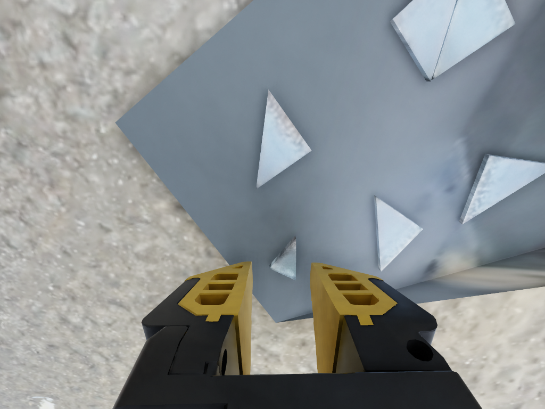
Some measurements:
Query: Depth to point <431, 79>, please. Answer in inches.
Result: Approx. 4.1 inches.
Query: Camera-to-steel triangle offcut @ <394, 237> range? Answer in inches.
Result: Approx. 5.2 inches.
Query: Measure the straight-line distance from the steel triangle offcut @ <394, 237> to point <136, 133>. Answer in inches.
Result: Approx. 5.3 inches.
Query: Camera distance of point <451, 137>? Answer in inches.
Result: Approx. 4.6 inches.
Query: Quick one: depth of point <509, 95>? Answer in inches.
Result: Approx. 4.3 inches.
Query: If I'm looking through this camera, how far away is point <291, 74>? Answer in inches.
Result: Approx. 4.2 inches.
